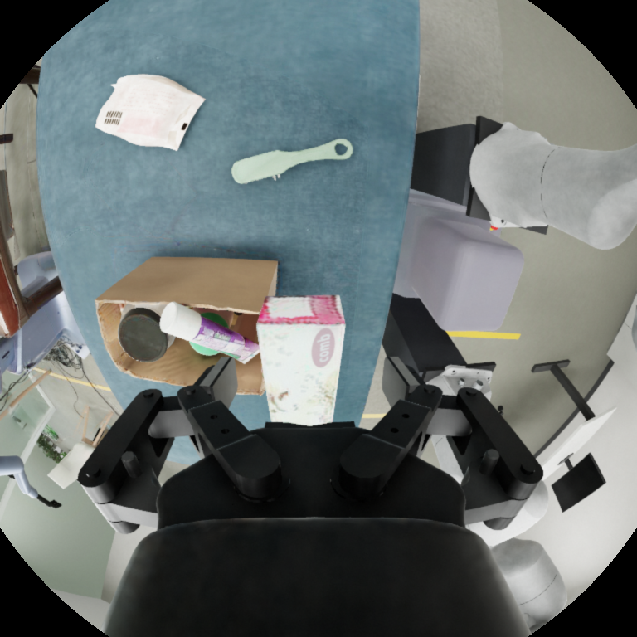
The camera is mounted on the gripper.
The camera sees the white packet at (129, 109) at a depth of 22 centimeters.
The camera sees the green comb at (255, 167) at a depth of 30 centimeters.
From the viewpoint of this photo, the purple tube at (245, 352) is 34 centimeters away.
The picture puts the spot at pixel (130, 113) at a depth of 22 centimeters.
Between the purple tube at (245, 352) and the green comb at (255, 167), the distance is 25 centimeters.
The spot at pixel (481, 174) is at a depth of 29 centimeters.
